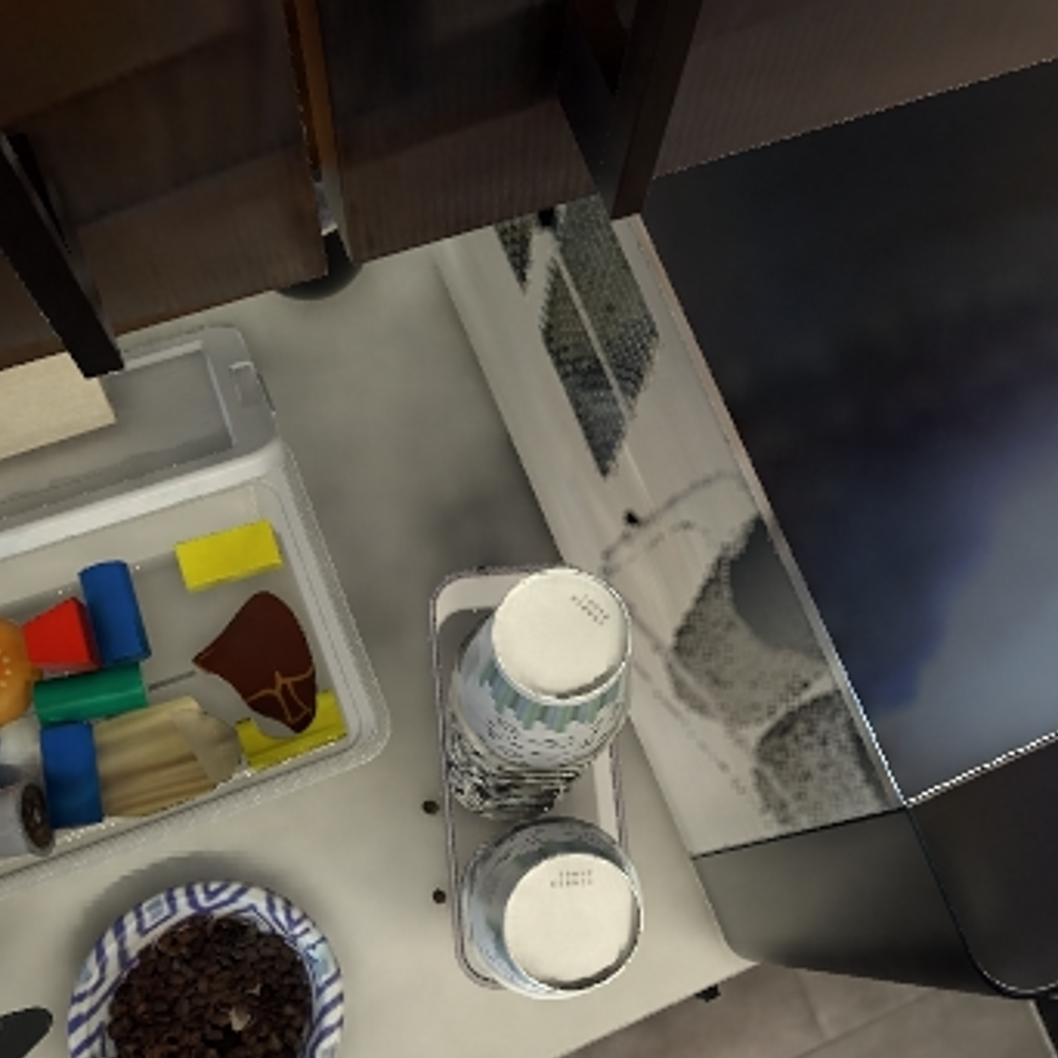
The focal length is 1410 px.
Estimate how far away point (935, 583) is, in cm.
50.9
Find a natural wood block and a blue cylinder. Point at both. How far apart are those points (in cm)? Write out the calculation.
Natural wood block: pixel (171, 778), depth: about 85.2 cm
Blue cylinder: pixel (112, 586), depth: about 85.4 cm
Gap across the image: about 12.2 cm
Depth gap = 85.4 - 85.2 = 0.2 cm
Straight-line distance = sqrt(gap across the image^2 + depth gap^2) = sqrt(12.2^2 + 0.2^2) = 12.2 cm
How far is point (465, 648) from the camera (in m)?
0.691
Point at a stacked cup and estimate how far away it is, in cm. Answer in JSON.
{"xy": [527, 691], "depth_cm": 57.9}
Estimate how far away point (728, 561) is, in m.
0.584
